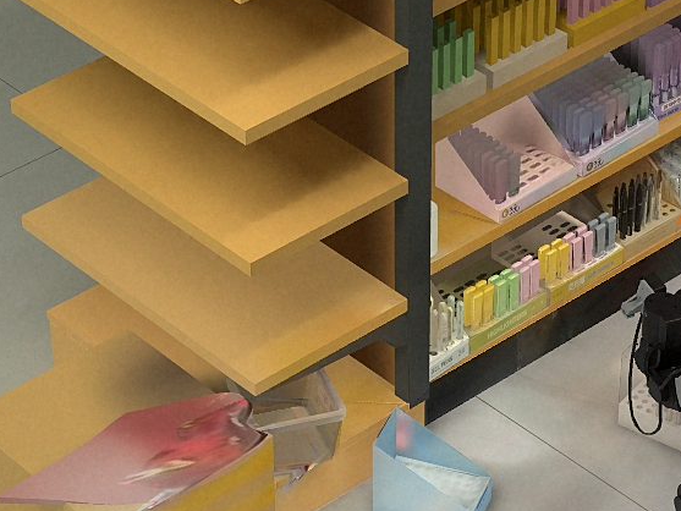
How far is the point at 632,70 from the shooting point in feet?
15.23

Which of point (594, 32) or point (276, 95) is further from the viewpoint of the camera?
point (594, 32)

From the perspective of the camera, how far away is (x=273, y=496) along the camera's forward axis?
424.7 cm

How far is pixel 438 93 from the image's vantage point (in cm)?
427.9

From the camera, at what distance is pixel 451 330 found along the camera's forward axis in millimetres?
4448

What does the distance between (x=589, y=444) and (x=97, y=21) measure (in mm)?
1067

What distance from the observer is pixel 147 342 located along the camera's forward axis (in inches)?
171.57

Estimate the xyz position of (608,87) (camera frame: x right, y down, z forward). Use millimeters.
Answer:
(430, -270, 4565)

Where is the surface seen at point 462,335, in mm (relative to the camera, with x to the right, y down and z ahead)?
(192, 126, 4472)

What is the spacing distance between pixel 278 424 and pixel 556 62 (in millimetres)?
726

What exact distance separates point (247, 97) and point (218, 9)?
23.7 centimetres

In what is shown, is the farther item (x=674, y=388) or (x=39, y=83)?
(x=39, y=83)

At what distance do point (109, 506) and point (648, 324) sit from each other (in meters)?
0.83

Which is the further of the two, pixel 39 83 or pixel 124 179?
pixel 39 83

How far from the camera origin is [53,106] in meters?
4.32

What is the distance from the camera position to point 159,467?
4.10 meters

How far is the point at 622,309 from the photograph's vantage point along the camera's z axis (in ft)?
14.23

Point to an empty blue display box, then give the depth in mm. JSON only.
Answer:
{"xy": [429, 478], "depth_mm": 4382}
